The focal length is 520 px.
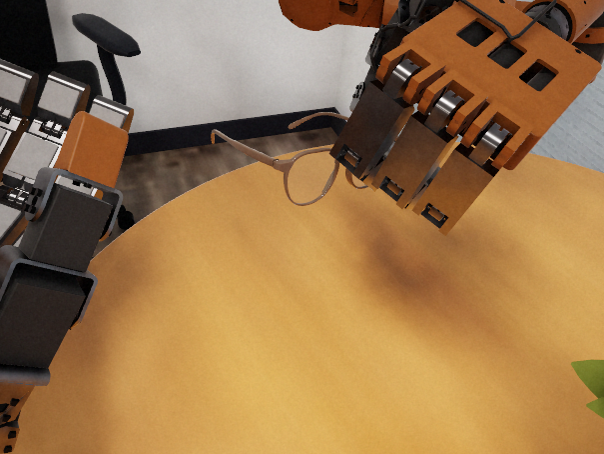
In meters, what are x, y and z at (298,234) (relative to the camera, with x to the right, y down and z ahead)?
(-0.005, 0.009, 0.643)

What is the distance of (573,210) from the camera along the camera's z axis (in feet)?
2.352

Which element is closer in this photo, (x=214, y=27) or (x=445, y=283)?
(x=445, y=283)

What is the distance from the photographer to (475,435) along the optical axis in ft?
1.517

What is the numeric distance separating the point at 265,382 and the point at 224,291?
0.397ft

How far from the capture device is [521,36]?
397 mm

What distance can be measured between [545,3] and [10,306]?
454 mm

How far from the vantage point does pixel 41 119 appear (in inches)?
16.52

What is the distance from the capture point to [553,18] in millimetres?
416

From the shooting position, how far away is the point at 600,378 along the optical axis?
268 millimetres

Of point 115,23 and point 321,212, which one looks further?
point 115,23

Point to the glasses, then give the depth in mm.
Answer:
(306, 188), 448 mm

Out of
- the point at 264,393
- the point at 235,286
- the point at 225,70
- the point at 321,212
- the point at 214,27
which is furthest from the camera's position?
the point at 225,70

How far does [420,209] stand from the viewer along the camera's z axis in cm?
37.9

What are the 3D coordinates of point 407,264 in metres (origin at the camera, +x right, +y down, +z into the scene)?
(0.127, 0.045, 0.617)

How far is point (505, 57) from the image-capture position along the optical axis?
1.271 ft

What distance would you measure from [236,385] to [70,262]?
27.0 cm

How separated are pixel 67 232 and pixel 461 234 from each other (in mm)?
523
